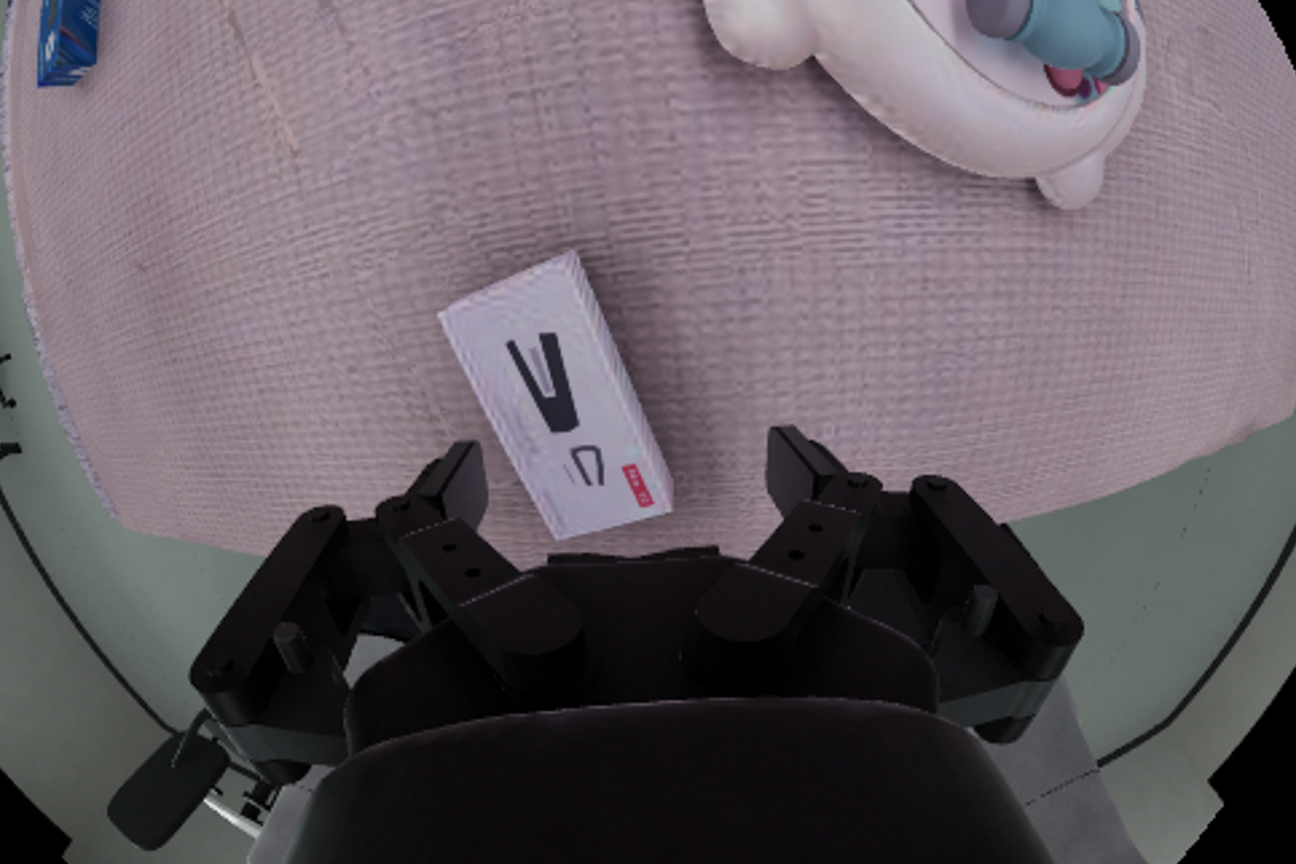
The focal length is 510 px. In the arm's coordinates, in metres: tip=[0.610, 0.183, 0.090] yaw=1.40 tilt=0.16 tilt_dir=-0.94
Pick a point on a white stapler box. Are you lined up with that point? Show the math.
White stapler box: pixel (588, 478)
Going straight down, the gripper lands at: (641, 356)
Gap right in the image ≈ -0.024 m
Gap up in the image ≈ -0.050 m
Image right, in the arm's axes = (cos(yaw), sin(yaw)) = (cos(1.40), sin(1.40)) = (0.170, 0.985)
Image up, in the arm's axes = (-sin(yaw), cos(yaw)) = (-0.985, 0.170)
Move = gap right × image right + gap up × image up = -0.024 × (0.170, 0.985) + (-0.050) × (-0.985, 0.170) = (0.045, -0.032) m
Target = tip + move = (0.610, 0.183) + (0.045, -0.032) = (0.655, 0.151) m
Length of the move = √(0.045² + (-0.032)²) = 0.055 m
Lined up (within 0.02 m)? 0.055 ≥ 0.02, so no
